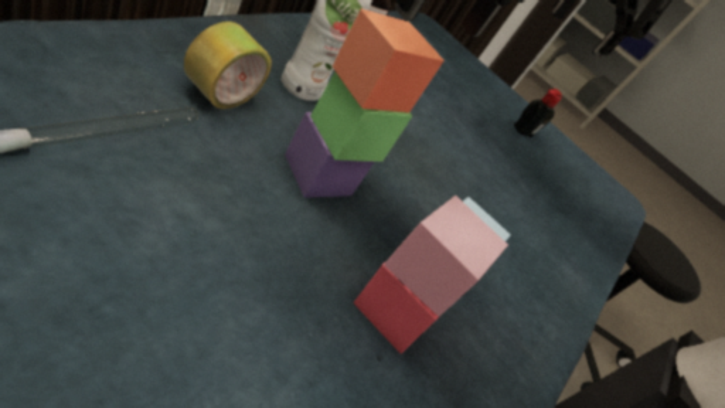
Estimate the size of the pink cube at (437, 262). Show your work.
Real size ~ 9.4 cm
Edge pixels: (411, 291), (480, 218)
Size in the image = sqrt((480 - 411)**2 + (291 - 218)**2) = 100 px
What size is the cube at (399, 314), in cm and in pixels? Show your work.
Real size ~ 7.0 cm
Edge pixels: (368, 283), (420, 335)
Size in the image = sqrt((420 - 368)**2 + (335 - 283)**2) = 74 px
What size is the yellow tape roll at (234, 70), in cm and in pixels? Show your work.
Real size ~ 9.8 cm
Edge pixels: (198, 36), (254, 93)
Size in the image = sqrt((254 - 198)**2 + (93 - 36)**2) = 80 px
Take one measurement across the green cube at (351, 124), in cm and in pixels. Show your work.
Real size ~ 9.7 cm
Edge pixels: (316, 105), (392, 146)
Size in the image = sqrt((392 - 316)**2 + (146 - 105)**2) = 86 px
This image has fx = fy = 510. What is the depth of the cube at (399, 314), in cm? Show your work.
Distance from the camera = focal length * real size / size in the image = 510 * 7.0 / 74 = 48.2 cm
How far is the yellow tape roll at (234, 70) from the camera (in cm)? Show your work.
Distance from the camera = focal length * real size / size in the image = 510 * 9.8 / 80 = 62.5 cm
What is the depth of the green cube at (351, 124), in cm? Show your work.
Distance from the camera = focal length * real size / size in the image = 510 * 9.7 / 86 = 57.5 cm
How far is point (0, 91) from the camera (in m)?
0.487
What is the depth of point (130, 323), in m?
0.399
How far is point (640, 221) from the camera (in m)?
1.009
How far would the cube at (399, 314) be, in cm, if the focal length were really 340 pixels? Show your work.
Distance from the camera = focal length * real size / size in the image = 340 * 7.0 / 74 = 32.2 cm
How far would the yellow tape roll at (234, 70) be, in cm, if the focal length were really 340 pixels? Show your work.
Distance from the camera = focal length * real size / size in the image = 340 * 9.8 / 80 = 41.7 cm
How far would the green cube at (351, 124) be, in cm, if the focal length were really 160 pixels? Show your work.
Distance from the camera = focal length * real size / size in the image = 160 * 9.7 / 86 = 18.0 cm
